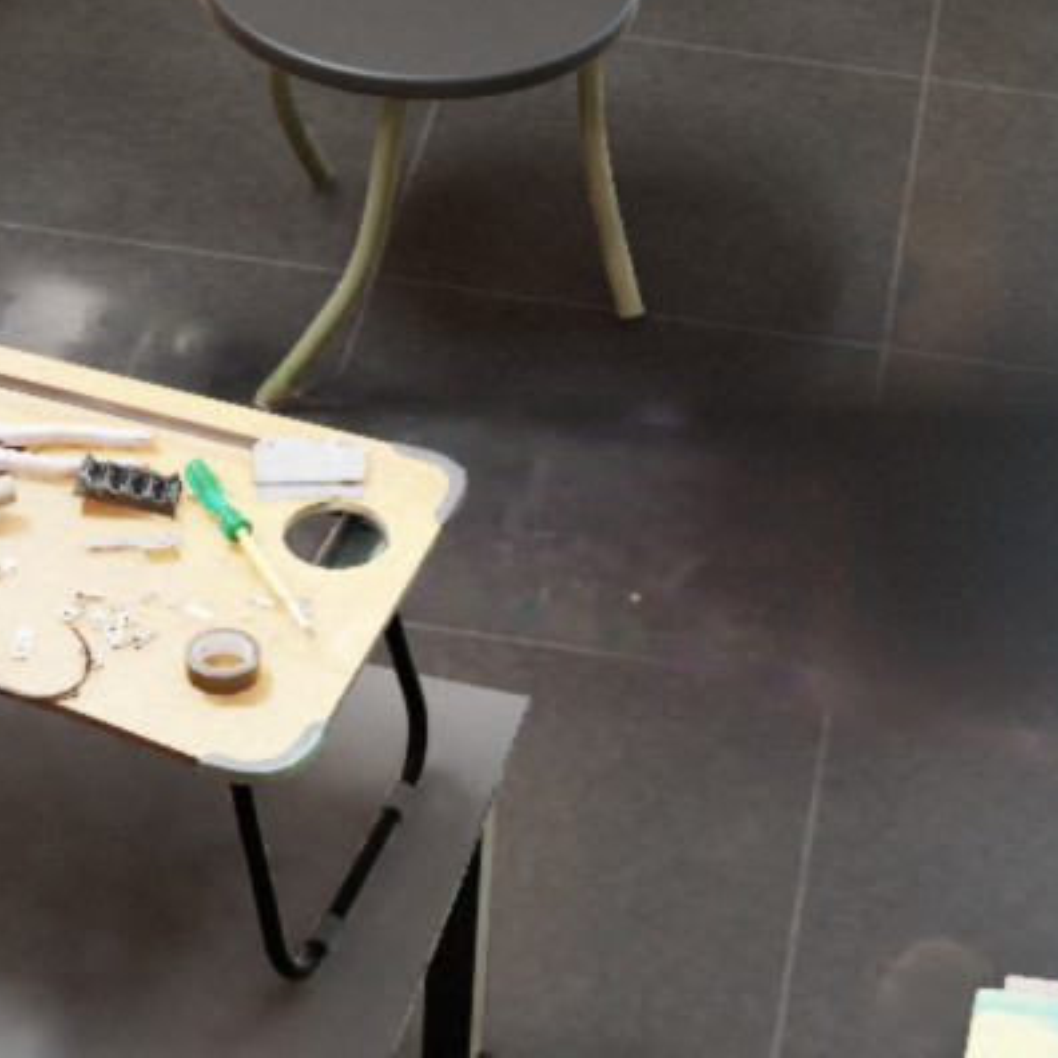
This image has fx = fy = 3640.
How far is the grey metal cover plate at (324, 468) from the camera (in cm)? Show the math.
Physical size ≈ 8.6 cm
Edges: (254, 467), (366, 467)
Apparent size = 366 - 254 = 112 px
Distance from the camera = focal length * physical size / apparent size = 3640 * 8.6 / 112 = 279.5 cm
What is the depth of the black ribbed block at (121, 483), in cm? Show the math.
Physical size ≈ 8.0 cm
Edges: (77, 474), (181, 496)
Apparent size = sqrt((181 - 77)^2 + (496 - 474)^2) = 106 px
Distance from the camera = focal length * physical size / apparent size = 3640 * 8.0 / 106 = 274.7 cm
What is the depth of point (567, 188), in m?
4.416
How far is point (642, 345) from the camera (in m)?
4.177
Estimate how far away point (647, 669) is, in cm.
373.8
